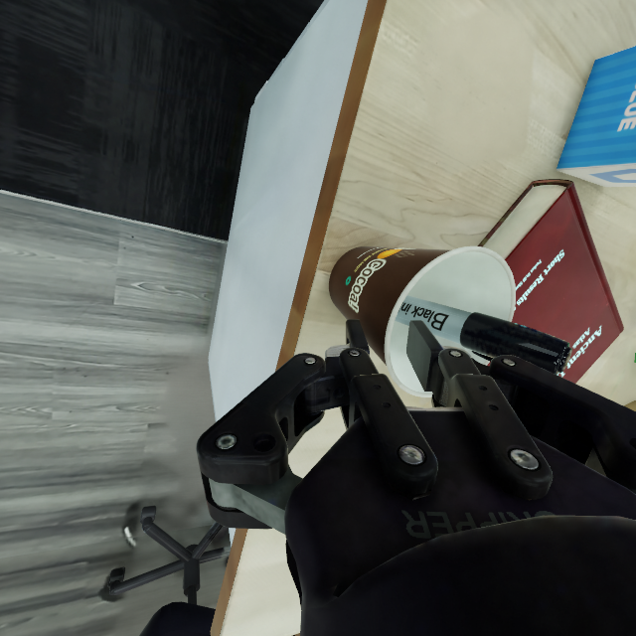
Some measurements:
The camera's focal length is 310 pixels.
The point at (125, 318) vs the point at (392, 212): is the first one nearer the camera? no
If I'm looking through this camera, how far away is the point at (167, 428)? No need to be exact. 119 centimeters
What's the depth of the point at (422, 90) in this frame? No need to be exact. 23 centimeters
